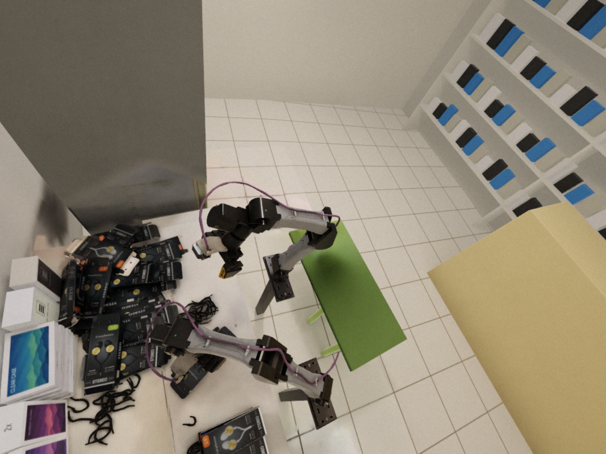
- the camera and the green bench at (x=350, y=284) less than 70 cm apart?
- No.
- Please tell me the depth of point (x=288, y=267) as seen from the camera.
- Roughly 101.8 cm from the viewpoint.
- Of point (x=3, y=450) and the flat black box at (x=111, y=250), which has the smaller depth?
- I'd say point (x=3, y=450).
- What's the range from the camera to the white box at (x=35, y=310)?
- Looks like 75.5 cm.
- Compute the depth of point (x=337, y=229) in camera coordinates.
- I'd estimate 161.3 cm.
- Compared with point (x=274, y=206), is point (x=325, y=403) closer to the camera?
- No.
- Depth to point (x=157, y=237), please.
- It's roughly 109.5 cm from the lens.
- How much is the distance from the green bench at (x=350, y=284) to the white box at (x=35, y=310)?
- 119.7 cm
